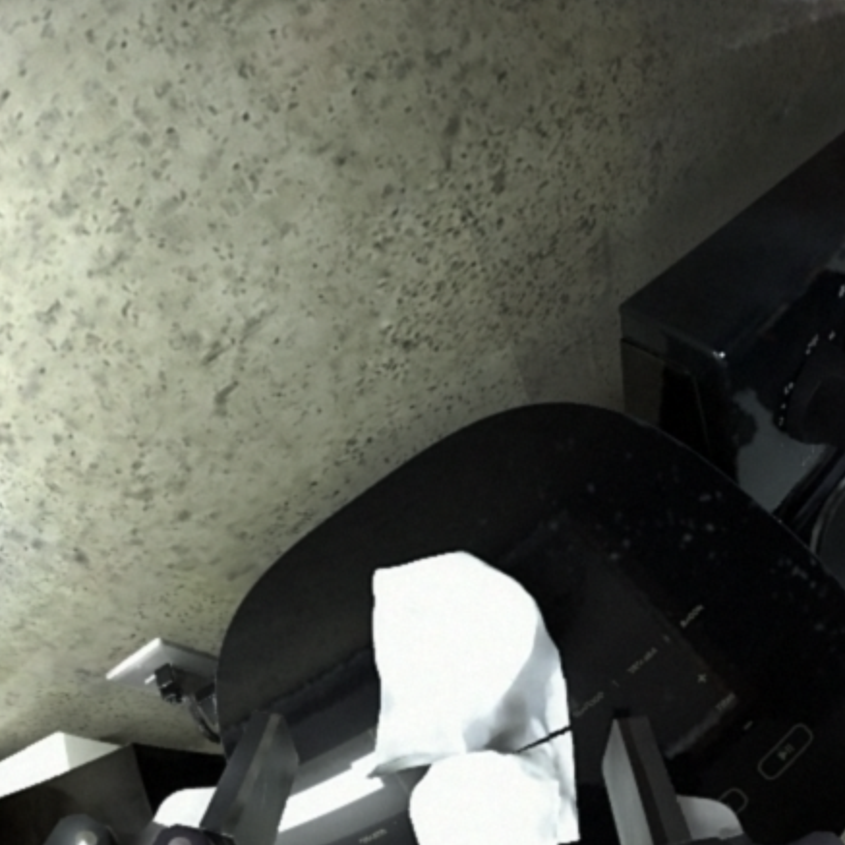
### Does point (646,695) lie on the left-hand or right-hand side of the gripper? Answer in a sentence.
In the photo, point (646,695) is found to the right of the gripper.

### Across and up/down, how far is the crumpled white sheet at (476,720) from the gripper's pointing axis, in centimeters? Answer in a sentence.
The gripper should go 0.7 cm to the right and 2.1 cm down.

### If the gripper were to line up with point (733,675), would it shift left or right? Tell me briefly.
To grasp point (733,675), the jaws have to slide right.

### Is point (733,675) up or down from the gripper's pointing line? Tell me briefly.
Go down.

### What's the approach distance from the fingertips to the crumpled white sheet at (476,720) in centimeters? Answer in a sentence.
The gripper's remaining advance to be level with the crumpled white sheet is 1.9 cm.

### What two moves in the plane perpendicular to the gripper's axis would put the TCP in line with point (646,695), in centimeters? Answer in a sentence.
The gripper should go 6.7 cm to the right and 3.4 cm down.

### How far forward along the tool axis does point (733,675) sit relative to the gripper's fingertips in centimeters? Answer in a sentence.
Ignoring sideways offset, point (733,675) is ahead of the fingertips along the tool axis by 3.2 cm.

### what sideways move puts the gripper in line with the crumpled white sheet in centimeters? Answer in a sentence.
Taken left-right from the claw, the crumpled white sheet is located 0.7 cm to the right.

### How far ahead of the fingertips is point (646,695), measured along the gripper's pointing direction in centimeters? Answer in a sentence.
The remaining forward travel before the fingers are even with point (646,695) is 3.7 cm.

